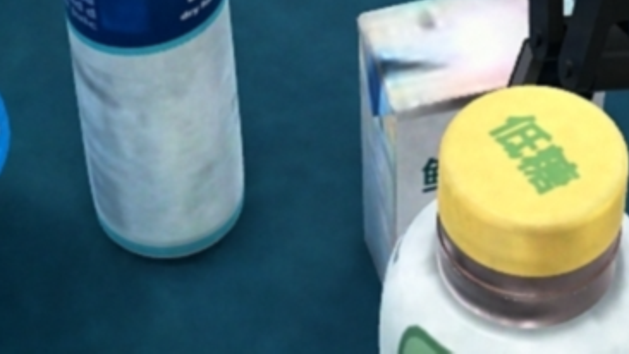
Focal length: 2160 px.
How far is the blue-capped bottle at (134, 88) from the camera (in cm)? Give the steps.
True size ~ 4.8 cm
Edge pixels: (77, 95), (235, 78)
Apparent size = sqrt((235 - 77)**2 + (95 - 78)**2) = 159 px
Depth = focal length * true size / apparent size = 2160 * 4.8 / 159 = 65.2 cm
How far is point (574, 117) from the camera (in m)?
0.462
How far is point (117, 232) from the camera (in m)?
0.698
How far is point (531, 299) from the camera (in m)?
0.459
